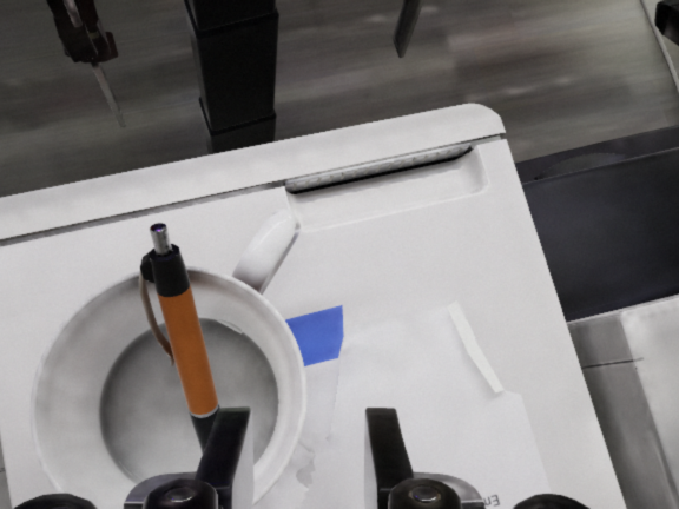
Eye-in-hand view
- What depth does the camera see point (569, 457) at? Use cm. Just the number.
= 34.3
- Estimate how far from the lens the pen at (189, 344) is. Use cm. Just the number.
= 25.1
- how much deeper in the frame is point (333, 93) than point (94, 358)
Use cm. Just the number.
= 116.7
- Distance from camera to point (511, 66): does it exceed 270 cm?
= No.
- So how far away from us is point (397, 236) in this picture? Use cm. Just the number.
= 35.7
